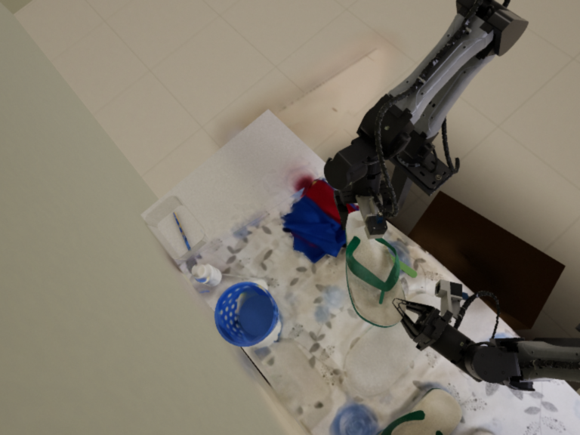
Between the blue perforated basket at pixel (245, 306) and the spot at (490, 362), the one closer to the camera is the spot at (490, 362).
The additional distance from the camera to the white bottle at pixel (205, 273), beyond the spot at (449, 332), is 16 centimeters.
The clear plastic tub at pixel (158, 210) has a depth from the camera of 100 centimeters.
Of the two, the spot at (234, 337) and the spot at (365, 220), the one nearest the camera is the spot at (365, 220).
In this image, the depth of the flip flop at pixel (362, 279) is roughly 77 centimeters.
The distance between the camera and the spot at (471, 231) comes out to 116 centimeters.
